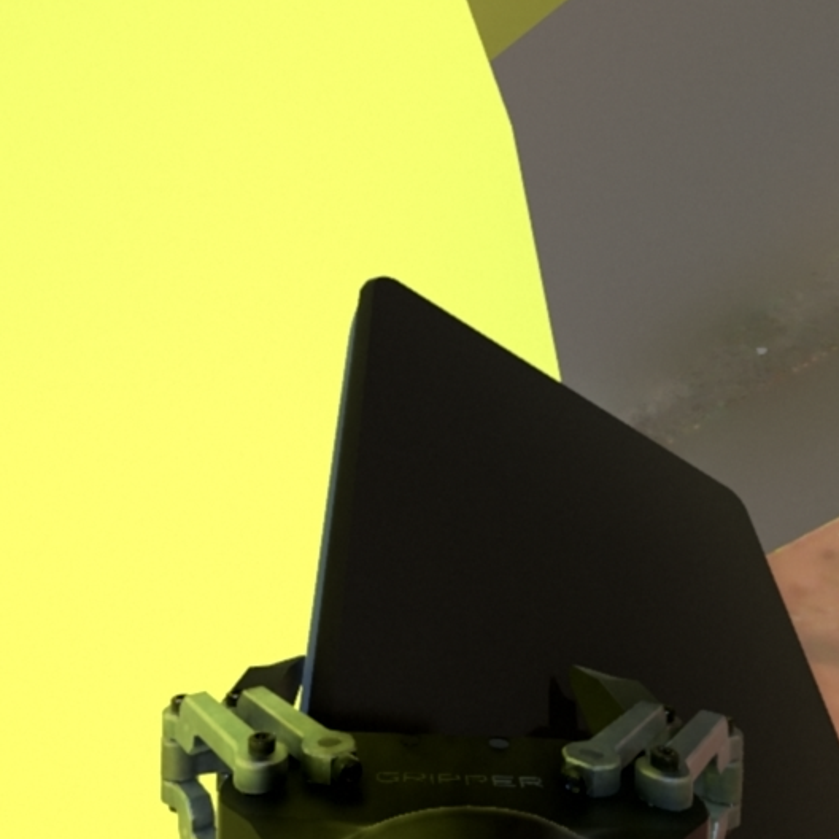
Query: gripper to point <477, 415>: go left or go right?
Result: right
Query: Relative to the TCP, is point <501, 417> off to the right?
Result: yes
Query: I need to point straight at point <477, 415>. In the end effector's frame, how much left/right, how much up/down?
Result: 24 mm right / 100 mm up
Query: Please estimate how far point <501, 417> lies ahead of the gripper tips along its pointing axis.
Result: 93 mm
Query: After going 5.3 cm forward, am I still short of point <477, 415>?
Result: yes
